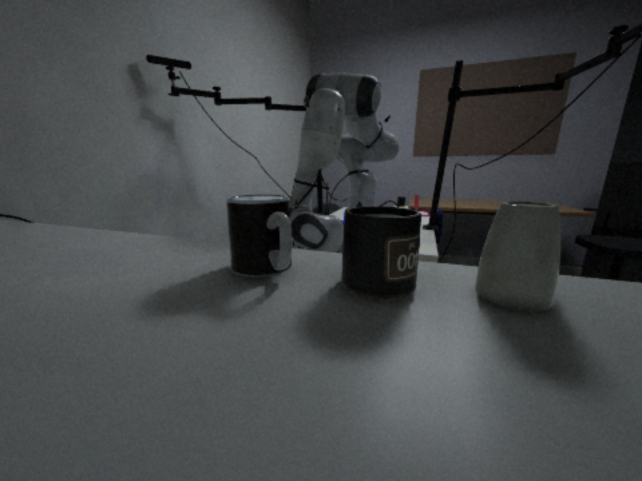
[request] If you stretched a string from the white mug near <532, 229> straight to the black mug near <365, 242>, how long would it be in centimeters? Number only.
[reply] 15.7
[request] Identify the one closer to the camera: the spot at pixel <320, 430> or the white mug near <532, 229>.
[reply] spot at pixel <320, 430>
[request] What distance is the black mug near <365, 242> from the camera at in centimeters? Number only.
[reply] 29.2
[request] How distant is the spot at pixel <109, 219> from the spot at pixel <113, 466> in centimeters? Number only.
[reply] 122.0
